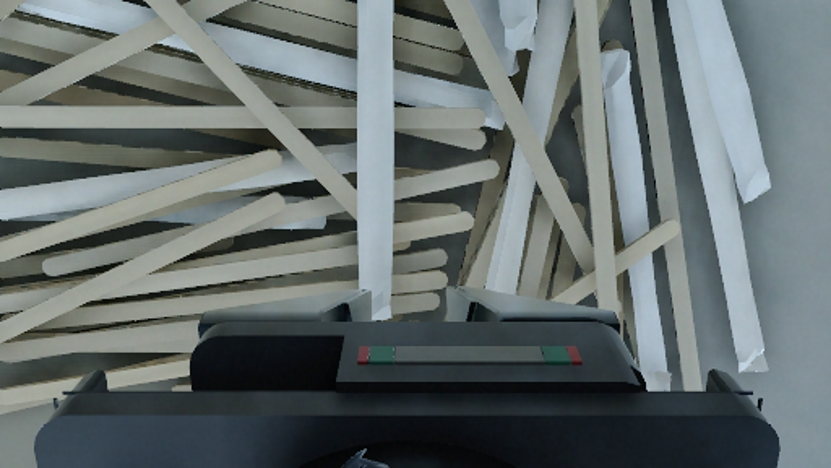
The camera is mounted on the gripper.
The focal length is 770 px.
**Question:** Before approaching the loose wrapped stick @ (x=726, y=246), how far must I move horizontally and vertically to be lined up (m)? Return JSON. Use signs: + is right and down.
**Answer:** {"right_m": 0.095, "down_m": -0.010}

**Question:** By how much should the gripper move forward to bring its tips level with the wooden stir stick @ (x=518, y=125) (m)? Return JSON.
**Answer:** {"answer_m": 0.021}

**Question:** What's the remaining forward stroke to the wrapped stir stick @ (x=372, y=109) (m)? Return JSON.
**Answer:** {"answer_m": 0.017}

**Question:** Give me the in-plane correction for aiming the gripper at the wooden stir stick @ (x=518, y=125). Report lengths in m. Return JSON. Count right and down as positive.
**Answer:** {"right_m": 0.030, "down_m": -0.048}

